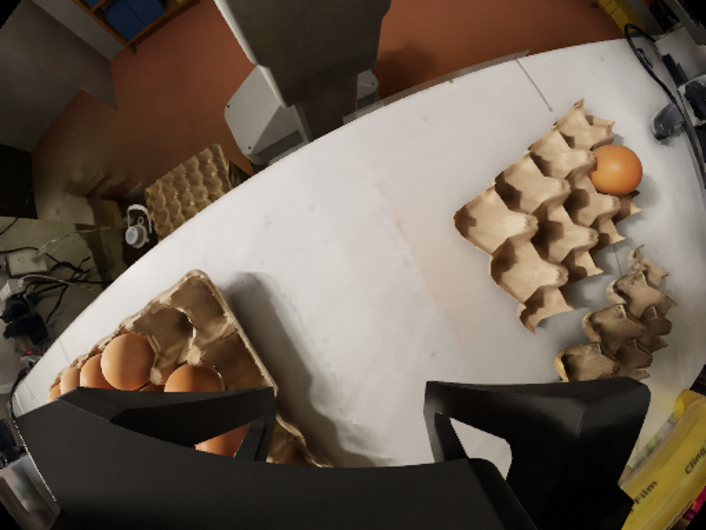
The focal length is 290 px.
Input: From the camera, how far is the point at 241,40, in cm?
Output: About 21.8 cm.
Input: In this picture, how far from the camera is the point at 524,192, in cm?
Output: About 20.4 cm.
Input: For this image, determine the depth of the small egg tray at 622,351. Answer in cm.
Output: About 20.5 cm.
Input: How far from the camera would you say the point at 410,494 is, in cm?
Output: About 2.2 cm.
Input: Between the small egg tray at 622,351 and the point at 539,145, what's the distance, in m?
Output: About 0.230 m.
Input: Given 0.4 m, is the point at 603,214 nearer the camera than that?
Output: Yep.
